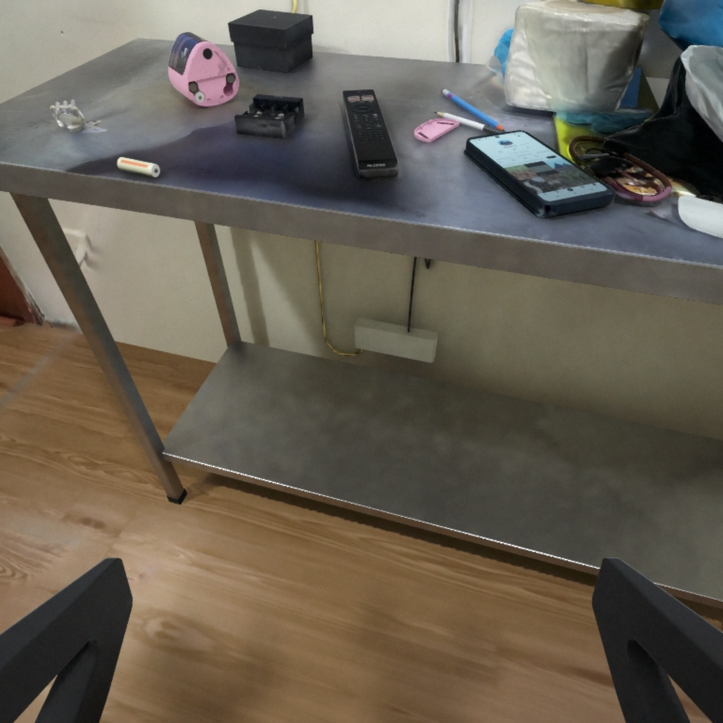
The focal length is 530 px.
Looking through the camera, the pink pencil sharpener at <207, 68> is about 71.8cm away.
In this image, the depth of the point at <79, 205> is roughly 137.7cm.
The distance separating the smartphone at <574, 190> and the black tv remote at <366, 106> is roughly 31.3cm.
The smartphone at <574, 190> is at a depth of 52.9cm.
The point at <528, 554> sits 103.7cm from the camera.
